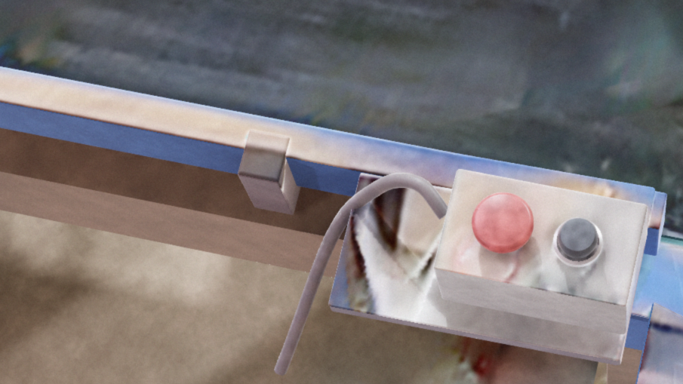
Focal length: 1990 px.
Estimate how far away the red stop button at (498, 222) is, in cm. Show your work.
True size ≈ 3.9 cm
Opposite edges: (471, 222), (534, 222)
Apparent size = 534 - 471 = 63 px
Depth = focal length * true size / apparent size = 1990 * 3.9 / 63 = 123.2 cm
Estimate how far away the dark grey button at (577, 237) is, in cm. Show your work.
True size ≈ 2.6 cm
Opposite edges: (577, 217), (577, 258)
Apparent size = 258 - 217 = 41 px
Depth = focal length * true size / apparent size = 1990 * 2.6 / 41 = 126.2 cm
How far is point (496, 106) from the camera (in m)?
1.431
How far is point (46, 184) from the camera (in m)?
1.477
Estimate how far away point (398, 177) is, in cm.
131.8
